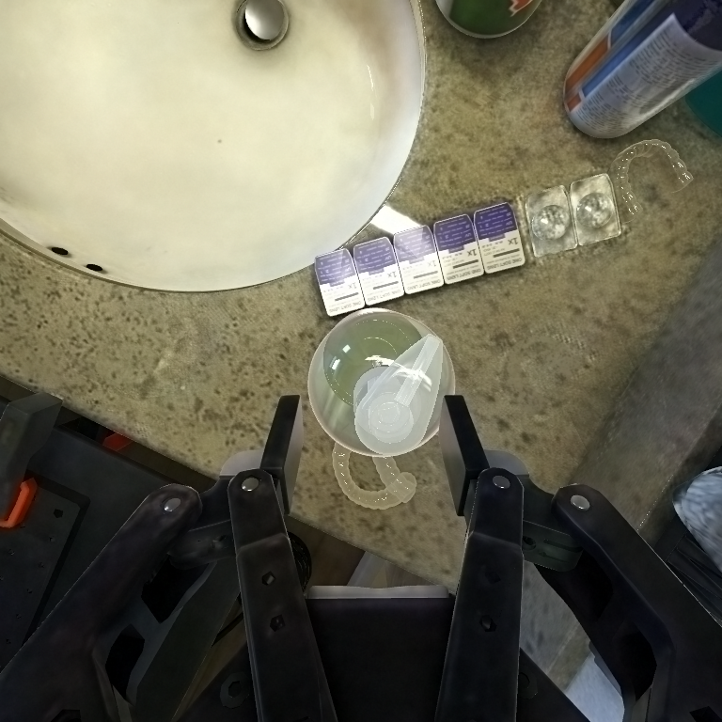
- If you stretched a string from the blister strip @ 419,250 straight to the spot at pixel 546,590, how long would it be?
(1) 25.8 centimetres (2) 55.8 centimetres
- 1
- Checking: how far is the dental retainer @ 649,149 from my camera right now?
(1) 27.7 centimetres (2) 55.6 centimetres
- 1
- What's the depth to the blister strip @ 419,250?
(1) 28.6 centimetres (2) 42.8 centimetres
- 1
